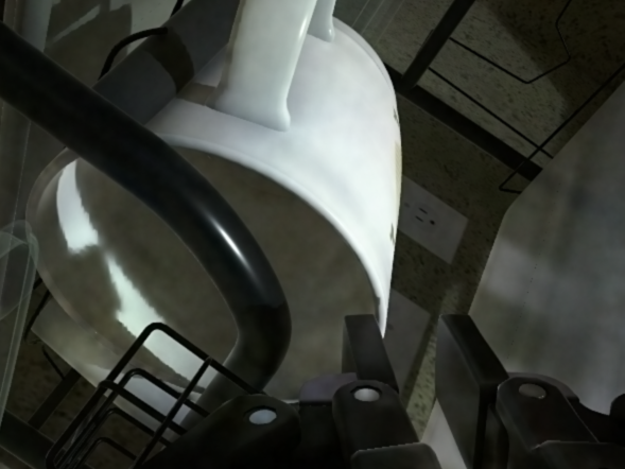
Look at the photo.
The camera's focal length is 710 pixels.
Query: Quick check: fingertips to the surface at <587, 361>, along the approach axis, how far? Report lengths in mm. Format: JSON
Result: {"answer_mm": 94}
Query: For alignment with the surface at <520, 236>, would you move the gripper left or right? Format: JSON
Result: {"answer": "right"}
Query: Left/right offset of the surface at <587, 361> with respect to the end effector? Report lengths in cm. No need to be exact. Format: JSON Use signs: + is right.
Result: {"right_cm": 9}
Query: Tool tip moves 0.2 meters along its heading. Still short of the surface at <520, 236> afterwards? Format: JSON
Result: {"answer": true}
